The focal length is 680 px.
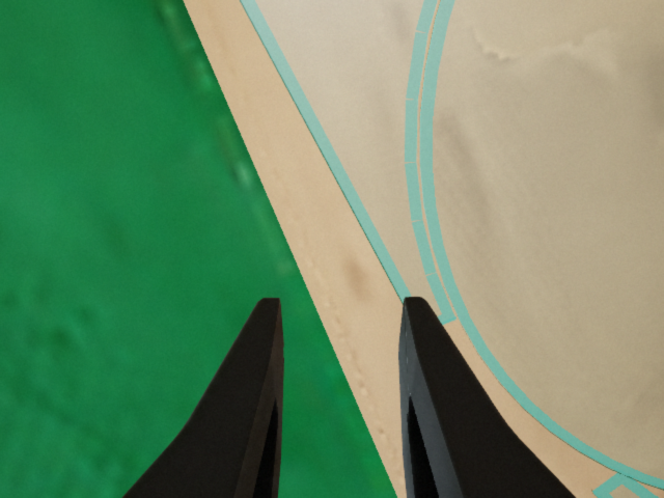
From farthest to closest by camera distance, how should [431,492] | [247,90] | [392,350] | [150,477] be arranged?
[392,350]
[247,90]
[431,492]
[150,477]

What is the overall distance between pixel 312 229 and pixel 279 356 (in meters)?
0.041

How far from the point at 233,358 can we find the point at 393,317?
64 millimetres

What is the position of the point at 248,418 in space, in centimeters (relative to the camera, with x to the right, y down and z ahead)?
(-0.9, 1.9, 7.6)

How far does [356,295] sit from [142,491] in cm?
8.4

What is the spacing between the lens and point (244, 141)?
0.437 feet

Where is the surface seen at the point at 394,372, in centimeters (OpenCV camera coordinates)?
(1.4, 2.8, 15.2)

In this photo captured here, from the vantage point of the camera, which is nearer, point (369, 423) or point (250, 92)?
point (250, 92)

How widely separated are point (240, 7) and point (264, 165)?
3.0 cm

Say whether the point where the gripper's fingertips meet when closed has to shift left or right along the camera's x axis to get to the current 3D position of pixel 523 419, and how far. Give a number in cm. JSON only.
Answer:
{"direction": "right", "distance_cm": 4.2}

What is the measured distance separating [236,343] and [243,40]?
0.203ft

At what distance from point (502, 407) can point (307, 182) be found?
6.8 centimetres

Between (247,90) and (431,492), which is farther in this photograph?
(247,90)

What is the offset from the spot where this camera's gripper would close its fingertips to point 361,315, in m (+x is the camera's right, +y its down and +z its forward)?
(0.005, 0.003, 0.036)

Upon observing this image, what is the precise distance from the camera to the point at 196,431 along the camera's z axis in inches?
2.92

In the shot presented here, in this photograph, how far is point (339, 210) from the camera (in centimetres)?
13.8

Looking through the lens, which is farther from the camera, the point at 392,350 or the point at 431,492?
the point at 392,350

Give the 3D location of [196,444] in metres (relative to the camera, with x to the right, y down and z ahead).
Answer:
(-0.014, 0.021, 0.072)

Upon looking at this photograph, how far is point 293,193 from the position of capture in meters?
0.137

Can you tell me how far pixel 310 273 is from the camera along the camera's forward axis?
14.3cm

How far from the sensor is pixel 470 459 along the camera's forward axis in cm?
7.0

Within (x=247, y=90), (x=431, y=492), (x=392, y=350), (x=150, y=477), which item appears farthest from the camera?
(x=392, y=350)

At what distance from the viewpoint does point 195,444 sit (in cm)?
7.2

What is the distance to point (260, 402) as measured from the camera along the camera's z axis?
0.268 feet

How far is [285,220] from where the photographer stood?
0.456ft

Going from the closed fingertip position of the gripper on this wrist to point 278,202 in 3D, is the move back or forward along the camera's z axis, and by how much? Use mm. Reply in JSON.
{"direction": "forward", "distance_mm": 27}

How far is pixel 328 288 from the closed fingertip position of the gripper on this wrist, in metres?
0.034
